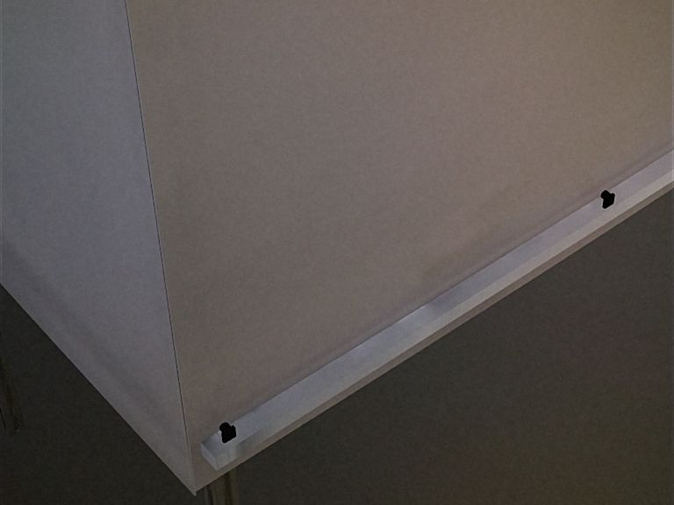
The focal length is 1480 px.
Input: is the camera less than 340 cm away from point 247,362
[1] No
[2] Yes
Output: [2]
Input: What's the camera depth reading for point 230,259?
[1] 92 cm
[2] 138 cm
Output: [2]
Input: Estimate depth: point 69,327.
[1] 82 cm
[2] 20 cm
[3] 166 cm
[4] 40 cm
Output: [3]
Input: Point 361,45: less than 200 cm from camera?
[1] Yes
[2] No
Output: [1]
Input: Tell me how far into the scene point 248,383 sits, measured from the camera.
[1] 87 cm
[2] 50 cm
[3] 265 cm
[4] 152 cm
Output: [4]
